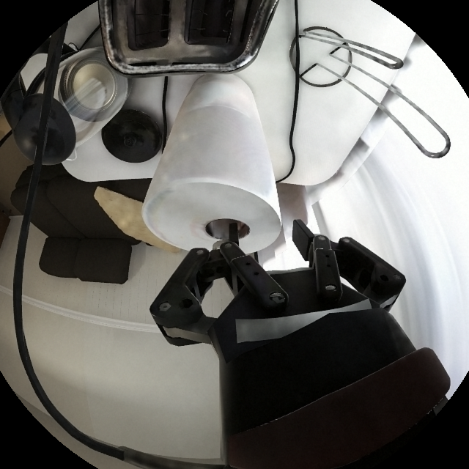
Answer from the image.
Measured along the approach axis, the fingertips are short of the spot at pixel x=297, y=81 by 18.1 cm.
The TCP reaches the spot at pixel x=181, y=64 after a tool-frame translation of 7.3 cm to the left, 15.4 cm up and 0.8 cm forward.
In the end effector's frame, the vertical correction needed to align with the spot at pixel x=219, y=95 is 14.1 cm up.
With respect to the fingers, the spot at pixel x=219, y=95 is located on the left.
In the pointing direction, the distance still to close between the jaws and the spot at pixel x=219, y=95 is 8.0 cm.
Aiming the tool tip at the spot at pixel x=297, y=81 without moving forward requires 9.0 cm to the right and 21.0 cm up.
